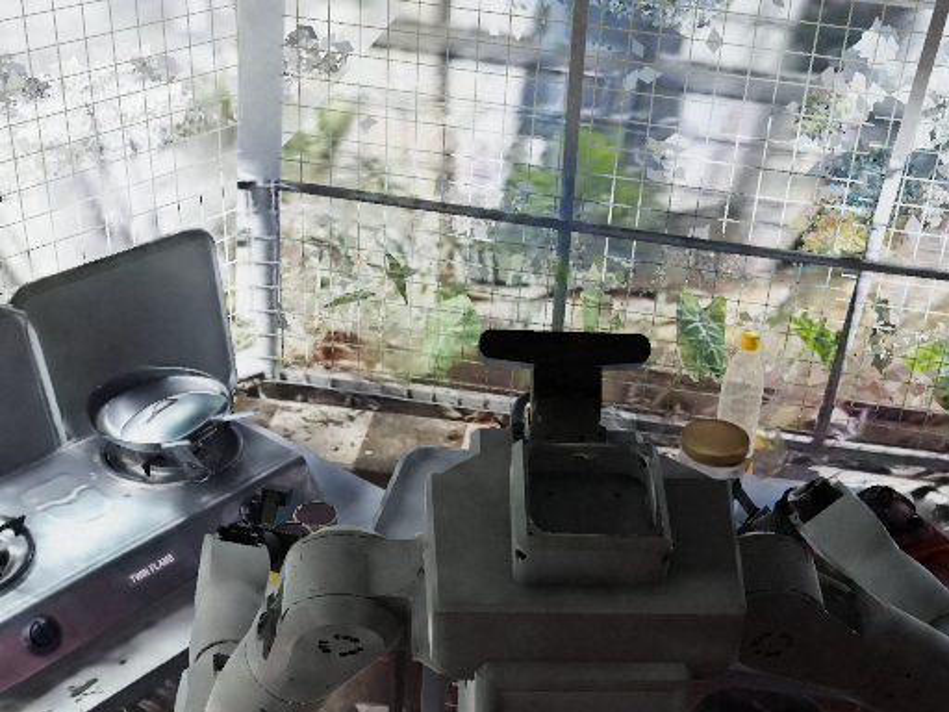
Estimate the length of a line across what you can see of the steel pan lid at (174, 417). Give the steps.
Actual size ≈ 18.9 cm
Edge pixels: (120, 431), (227, 405)
Size in pixels = √((227 − 120)² + (431 − 405)²) = 110 px
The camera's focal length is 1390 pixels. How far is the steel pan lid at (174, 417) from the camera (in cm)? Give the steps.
Depth = focal length × actual size / size in pixels = 1390 × 18.9 / 110 = 238.8 cm
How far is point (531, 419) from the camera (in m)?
1.387
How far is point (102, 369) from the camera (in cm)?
252.3
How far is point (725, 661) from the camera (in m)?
1.174
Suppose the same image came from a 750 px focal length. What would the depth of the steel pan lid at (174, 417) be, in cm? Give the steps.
Depth = focal length × actual size / size in pixels = 750 × 18.9 / 110 = 128.9 cm
